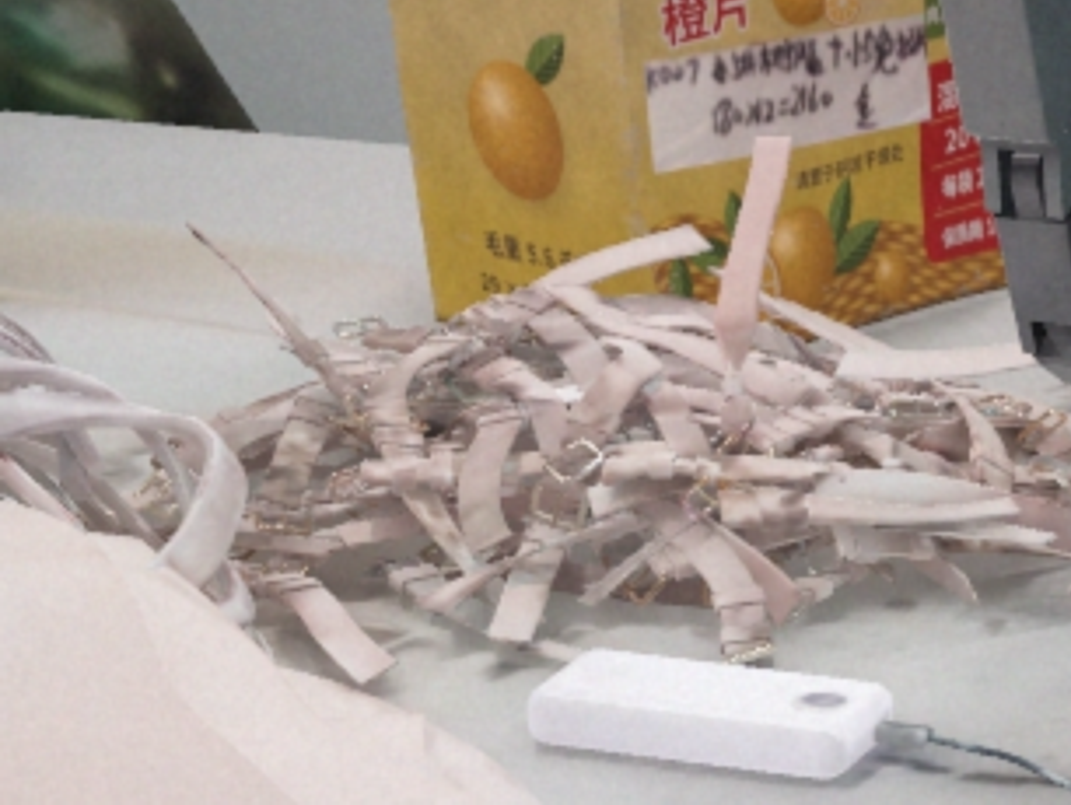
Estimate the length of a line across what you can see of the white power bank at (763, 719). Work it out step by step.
True size ≈ 17.4 cm
Opposite edges: (532, 691), (927, 740)
Size in pixels = √((927 - 532)² + (740 - 691)²) = 398 px
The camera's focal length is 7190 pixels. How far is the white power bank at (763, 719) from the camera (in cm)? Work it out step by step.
Distance from the camera = focal length · true size / size in pixels = 7190 · 17.4 / 398 = 314.3 cm
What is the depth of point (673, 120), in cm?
364.3
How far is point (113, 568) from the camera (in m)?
3.10
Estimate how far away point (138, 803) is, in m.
2.96
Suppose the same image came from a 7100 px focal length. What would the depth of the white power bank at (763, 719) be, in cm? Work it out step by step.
Distance from the camera = focal length · true size / size in pixels = 7100 · 17.4 / 398 = 310.4 cm
